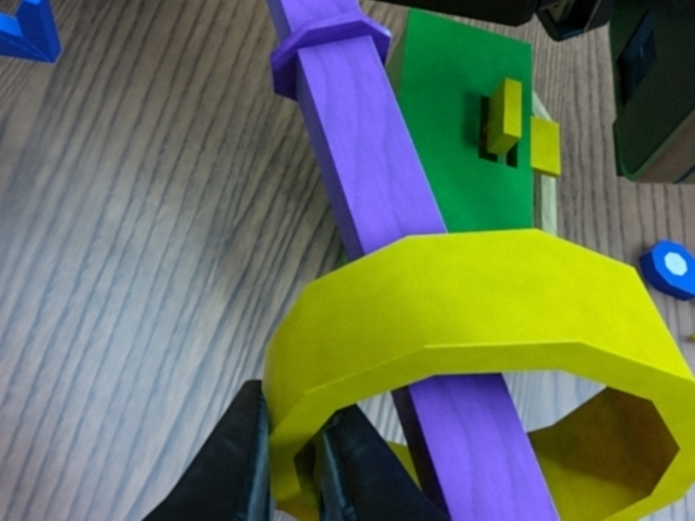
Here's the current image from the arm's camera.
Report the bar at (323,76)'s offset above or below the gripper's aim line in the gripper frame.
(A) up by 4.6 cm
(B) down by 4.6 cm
A
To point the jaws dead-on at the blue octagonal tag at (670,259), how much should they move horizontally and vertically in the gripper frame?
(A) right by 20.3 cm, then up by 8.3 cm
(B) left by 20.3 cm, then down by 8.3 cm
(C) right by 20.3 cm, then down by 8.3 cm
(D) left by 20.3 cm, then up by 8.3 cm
C
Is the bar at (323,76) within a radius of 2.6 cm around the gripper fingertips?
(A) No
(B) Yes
A
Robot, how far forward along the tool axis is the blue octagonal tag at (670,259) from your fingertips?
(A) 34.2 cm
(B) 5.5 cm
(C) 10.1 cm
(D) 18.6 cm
D
